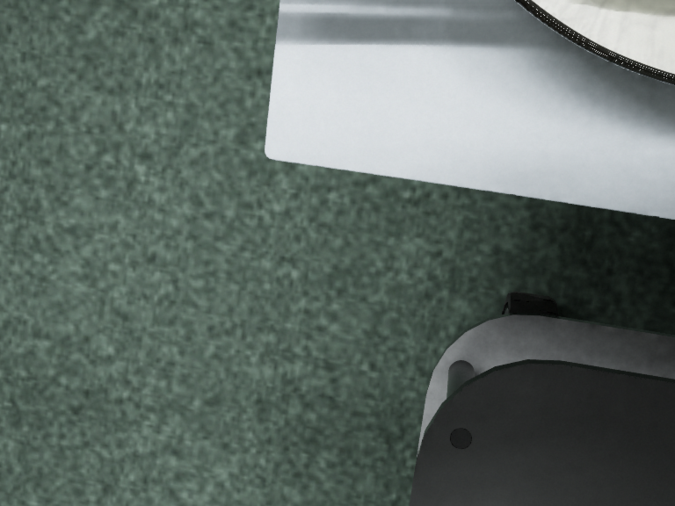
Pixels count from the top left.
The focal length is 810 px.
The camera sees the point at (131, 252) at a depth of 912 millimeters.
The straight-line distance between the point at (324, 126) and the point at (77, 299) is 774 millimeters.
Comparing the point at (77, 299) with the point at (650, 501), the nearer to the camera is the point at (650, 501).
